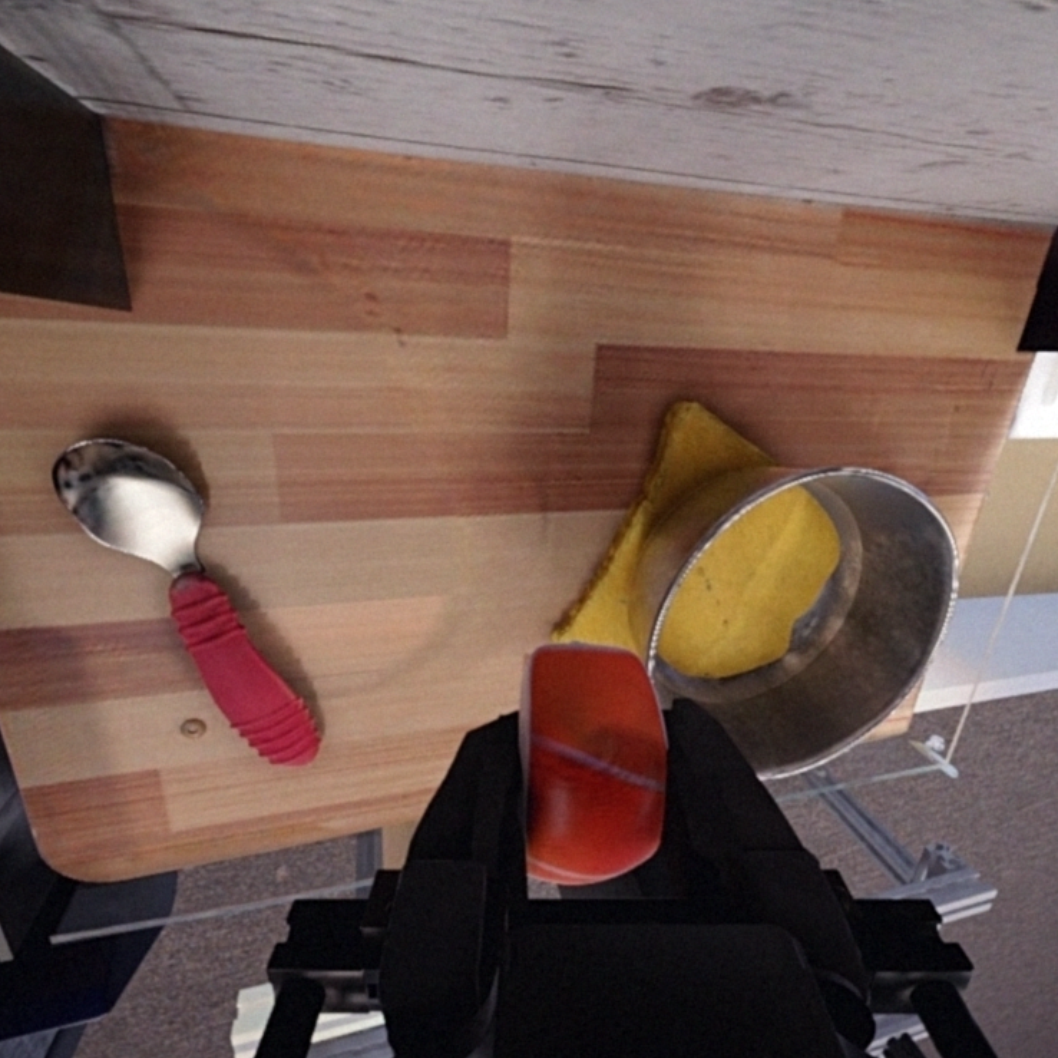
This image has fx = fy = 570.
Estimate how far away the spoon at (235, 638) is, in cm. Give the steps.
True span ≈ 12.3 cm
Endpoints: (87, 440), (318, 749)
Span in the image = √((318 − 87)² + (749 − 440)²) = 386 px
Distance from the camera = focal length × true span / span in the image = 570 × 12.3 / 386 = 18.2 cm
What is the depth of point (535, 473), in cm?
20.3
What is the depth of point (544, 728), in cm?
10.6
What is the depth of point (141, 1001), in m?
0.90
